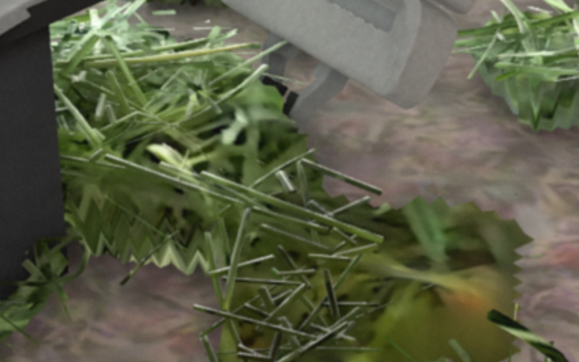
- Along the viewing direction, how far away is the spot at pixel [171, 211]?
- approximately 108.2 cm
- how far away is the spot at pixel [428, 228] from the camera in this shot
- approximately 111.8 cm
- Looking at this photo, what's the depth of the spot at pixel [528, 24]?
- approximately 128.2 cm
